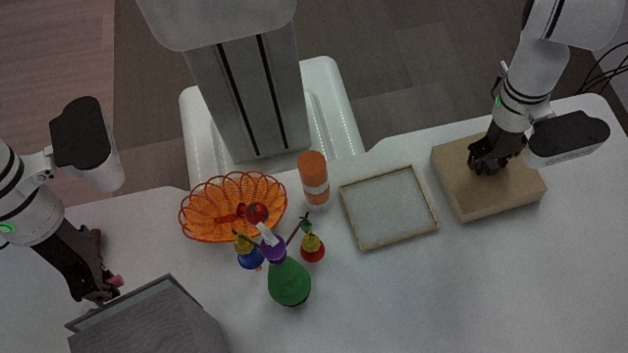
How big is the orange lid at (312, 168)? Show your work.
True size ~ 5.6 cm
Edges: (309, 151), (316, 187)
Size in pixels = sqrt((316 - 309)**2 + (187 - 151)**2) = 37 px
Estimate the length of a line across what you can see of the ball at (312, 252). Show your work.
True size ~ 3.9 cm
Edges: (300, 255), (325, 250)
Size in pixels = sqrt((325 - 300)**2 + (255 - 250)**2) = 25 px
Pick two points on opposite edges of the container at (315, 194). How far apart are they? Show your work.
True size ~ 4.1 cm
Edges: (305, 197), (330, 191)
Size in pixels = sqrt((330 - 305)**2 + (197 - 191)**2) = 26 px
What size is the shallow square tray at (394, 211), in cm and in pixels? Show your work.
True size ~ 13.3 cm
Edges: (349, 218), (425, 195)
Size in pixels = sqrt((425 - 349)**2 + (218 - 195)**2) = 79 px
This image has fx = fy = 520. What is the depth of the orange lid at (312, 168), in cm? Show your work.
Distance = focal length * true size / size in pixels = 520 * 5.6 / 37 = 78.7 cm
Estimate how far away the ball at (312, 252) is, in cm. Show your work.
Distance = focal length * true size / size in pixels = 520 * 3.9 / 25 = 81.1 cm
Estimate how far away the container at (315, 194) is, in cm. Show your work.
Distance = focal length * true size / size in pixels = 520 * 4.1 / 26 = 82.0 cm
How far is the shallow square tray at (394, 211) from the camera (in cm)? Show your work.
Distance = focal length * true size / size in pixels = 520 * 13.3 / 79 = 87.5 cm
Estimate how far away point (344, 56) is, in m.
1.961
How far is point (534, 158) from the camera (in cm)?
61.3
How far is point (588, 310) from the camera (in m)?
0.769
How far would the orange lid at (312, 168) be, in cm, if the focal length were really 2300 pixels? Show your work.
Distance = focal length * true size / size in pixels = 2300 * 5.6 / 37 = 348.1 cm
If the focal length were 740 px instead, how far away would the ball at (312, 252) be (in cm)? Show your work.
Distance = focal length * true size / size in pixels = 740 * 3.9 / 25 = 115.4 cm
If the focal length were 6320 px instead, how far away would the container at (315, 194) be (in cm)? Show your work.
Distance = focal length * true size / size in pixels = 6320 * 4.1 / 26 = 996.6 cm
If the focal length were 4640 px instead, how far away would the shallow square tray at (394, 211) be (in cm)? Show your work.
Distance = focal length * true size / size in pixels = 4640 * 13.3 / 79 = 781.2 cm
